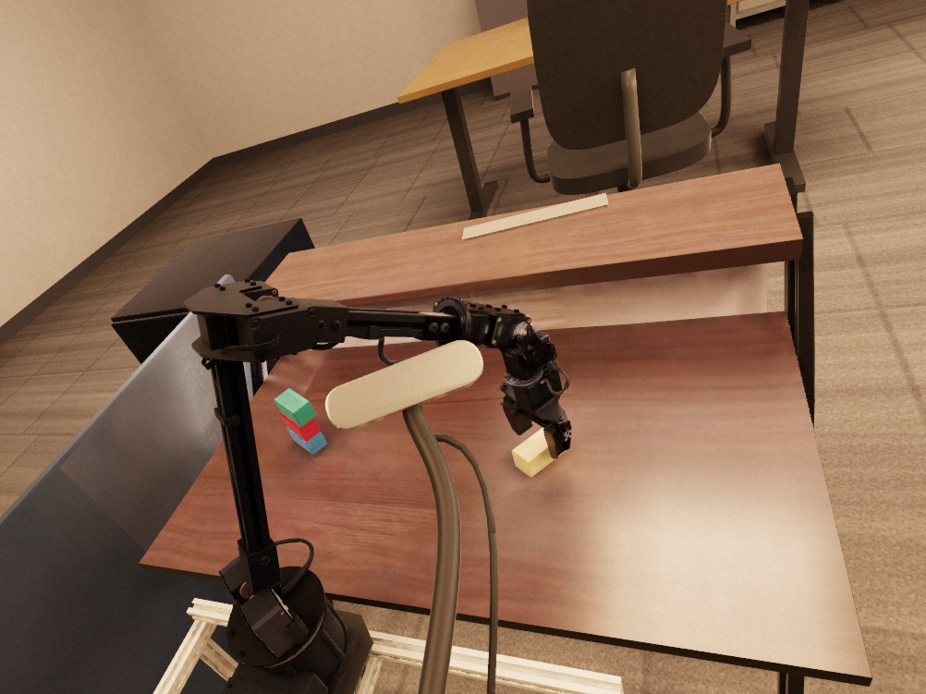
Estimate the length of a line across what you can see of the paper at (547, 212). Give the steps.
Physical size: about 21.5 cm
Edge pixels: (463, 234), (607, 198)
Size in the image = sqrt((607 - 463)^2 + (234 - 198)^2) = 148 px
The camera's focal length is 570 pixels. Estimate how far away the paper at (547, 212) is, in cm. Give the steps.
Depth = focal length * physical size / size in the image = 570 * 21.5 / 148 = 82.8 cm
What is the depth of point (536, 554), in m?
0.590
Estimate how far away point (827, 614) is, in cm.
46.1
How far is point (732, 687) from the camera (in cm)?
106.3
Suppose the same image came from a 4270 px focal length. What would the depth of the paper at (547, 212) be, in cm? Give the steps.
Depth = focal length * physical size / size in the image = 4270 * 21.5 / 148 = 620.3 cm
